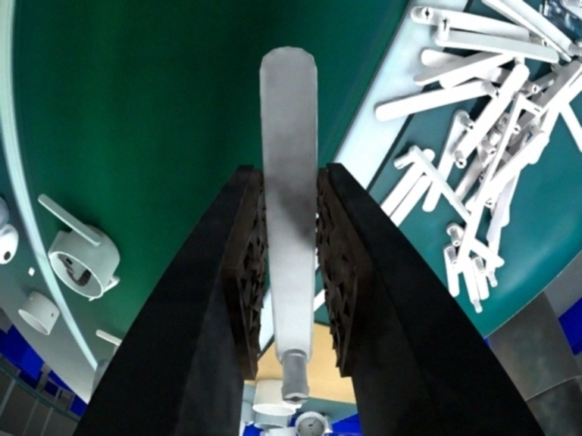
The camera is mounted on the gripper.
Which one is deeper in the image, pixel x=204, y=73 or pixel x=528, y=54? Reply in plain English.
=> I think pixel x=204, y=73.
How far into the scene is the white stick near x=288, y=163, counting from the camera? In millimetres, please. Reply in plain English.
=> About 72 mm.
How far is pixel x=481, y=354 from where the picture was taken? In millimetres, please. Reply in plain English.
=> About 20 mm from the camera.
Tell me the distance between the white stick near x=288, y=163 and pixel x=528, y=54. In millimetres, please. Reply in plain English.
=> roughly 215 mm
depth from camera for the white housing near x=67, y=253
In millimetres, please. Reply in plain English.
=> About 284 mm.
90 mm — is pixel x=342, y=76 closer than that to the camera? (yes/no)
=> No
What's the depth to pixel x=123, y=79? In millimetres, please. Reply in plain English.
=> Depth: 219 mm.
